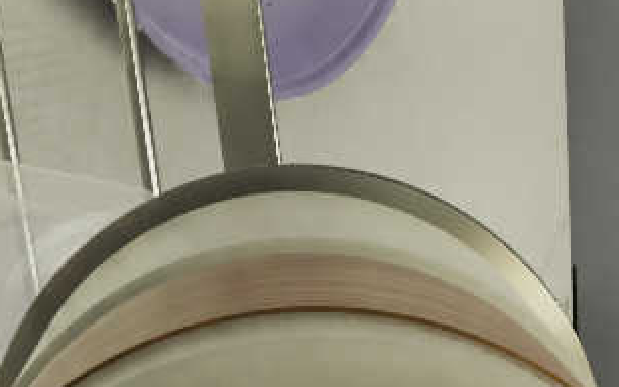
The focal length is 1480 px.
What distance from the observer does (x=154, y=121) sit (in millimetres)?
429

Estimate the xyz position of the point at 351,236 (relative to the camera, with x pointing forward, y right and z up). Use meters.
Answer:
(0.146, 0.004, -0.004)

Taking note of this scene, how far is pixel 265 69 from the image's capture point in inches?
11.07

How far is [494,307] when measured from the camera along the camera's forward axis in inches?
5.61

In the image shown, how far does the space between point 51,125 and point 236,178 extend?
0.222 metres

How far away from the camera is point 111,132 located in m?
0.413

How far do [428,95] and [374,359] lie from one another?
468 millimetres

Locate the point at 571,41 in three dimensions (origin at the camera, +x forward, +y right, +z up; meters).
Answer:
(0.712, 0.124, 0.072)

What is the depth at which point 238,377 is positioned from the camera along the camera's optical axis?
0.104m

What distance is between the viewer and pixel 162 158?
1.419 feet

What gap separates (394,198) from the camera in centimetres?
18.0

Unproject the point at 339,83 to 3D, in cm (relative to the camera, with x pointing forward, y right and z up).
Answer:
(51.4, 1.0, 3.8)

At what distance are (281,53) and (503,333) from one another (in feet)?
1.111

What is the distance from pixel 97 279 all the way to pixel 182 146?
277mm

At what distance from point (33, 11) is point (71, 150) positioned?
3.9cm

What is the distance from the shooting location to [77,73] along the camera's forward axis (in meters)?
0.400

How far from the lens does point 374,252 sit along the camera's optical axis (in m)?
0.143
